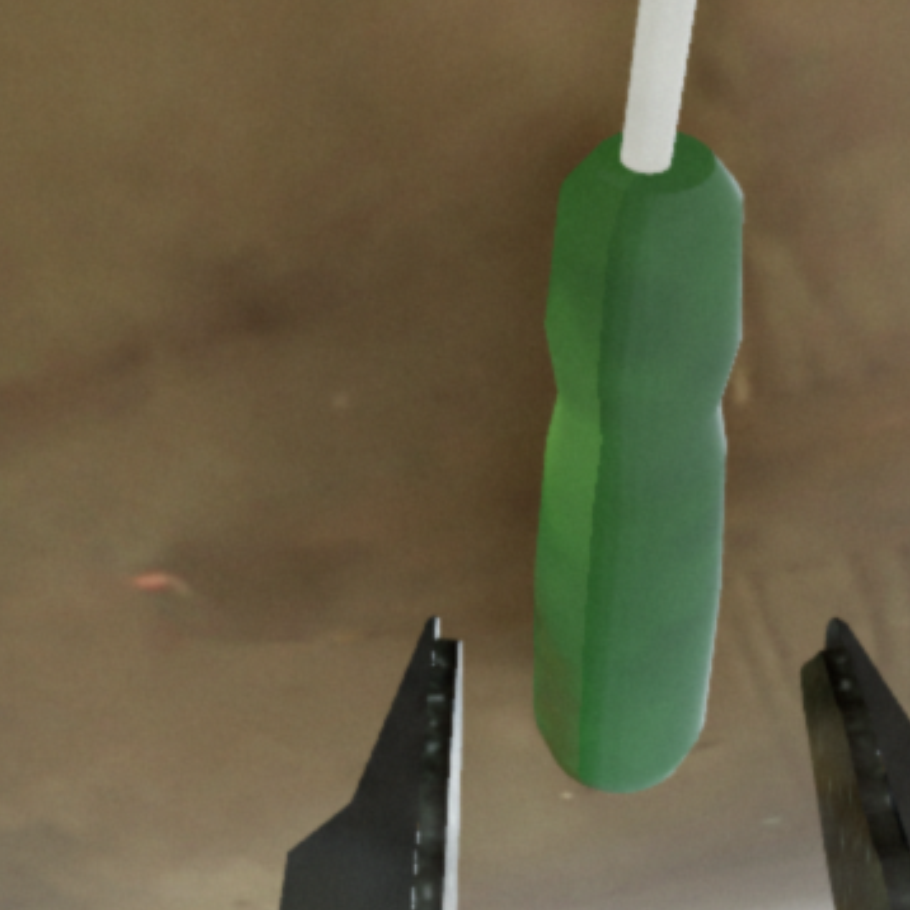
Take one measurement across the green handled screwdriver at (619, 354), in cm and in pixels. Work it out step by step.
Real size ~ 1.9 cm
Edge pixels: (549, 351), (734, 359)
Size in the image = sqrt((734 - 549)**2 + (359 - 351)**2) = 185 px
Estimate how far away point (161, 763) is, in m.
0.22
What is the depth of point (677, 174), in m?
0.12
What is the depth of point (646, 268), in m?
0.12
